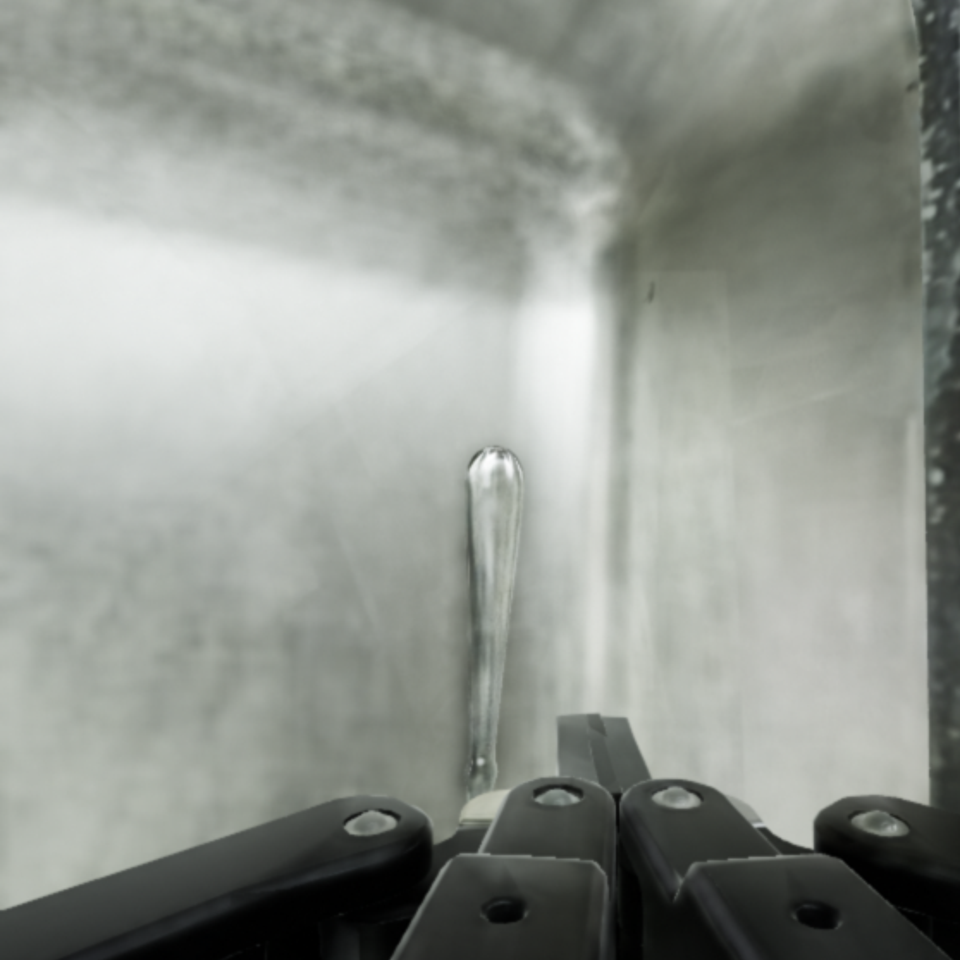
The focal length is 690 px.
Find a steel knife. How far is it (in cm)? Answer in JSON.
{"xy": [489, 482], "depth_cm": 23.9}
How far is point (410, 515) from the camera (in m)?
0.229
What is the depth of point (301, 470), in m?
0.213
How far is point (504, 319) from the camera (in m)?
0.251
